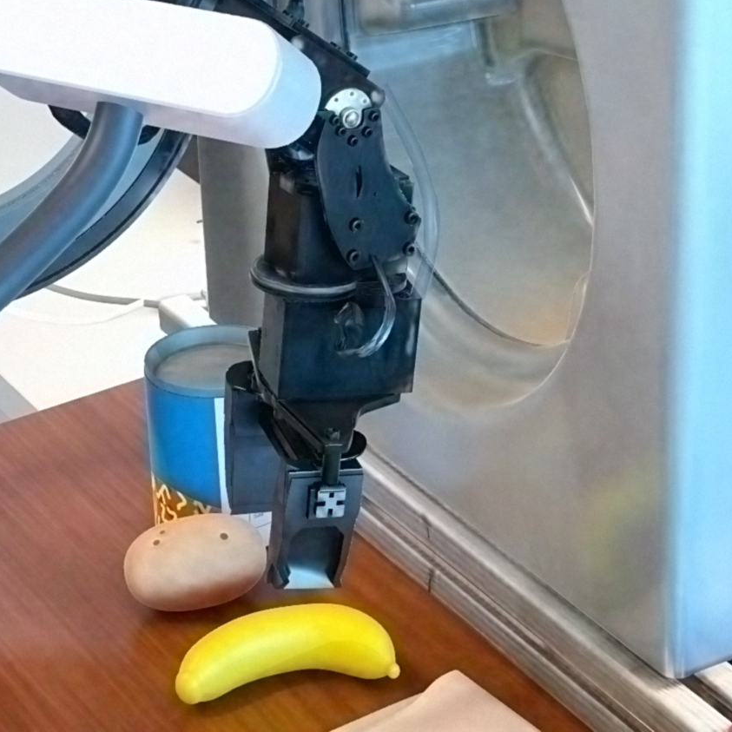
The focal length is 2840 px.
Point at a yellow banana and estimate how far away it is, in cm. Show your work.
Position in the image: (297, 647)
Endpoints: (181, 662), (388, 635)
Size in pixels = sqrt((388 - 181)^2 + (662 - 635)^2) = 209 px
Real size: about 8.4 cm
Distance from the camera = focal length * real size / size in pixels = 2840 * 8.4 / 209 = 114.1 cm
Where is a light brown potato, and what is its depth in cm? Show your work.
Position in the image: (219, 568)
Endpoints: (125, 576), (265, 548)
Size in pixels = sqrt((265 - 125)^2 + (576 - 548)^2) = 143 px
Real size: about 6.0 cm
Distance from the camera = focal length * real size / size in pixels = 2840 * 6.0 / 143 = 119.2 cm
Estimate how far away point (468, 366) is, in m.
1.201
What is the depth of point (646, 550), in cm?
105.7
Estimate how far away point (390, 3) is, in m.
1.239
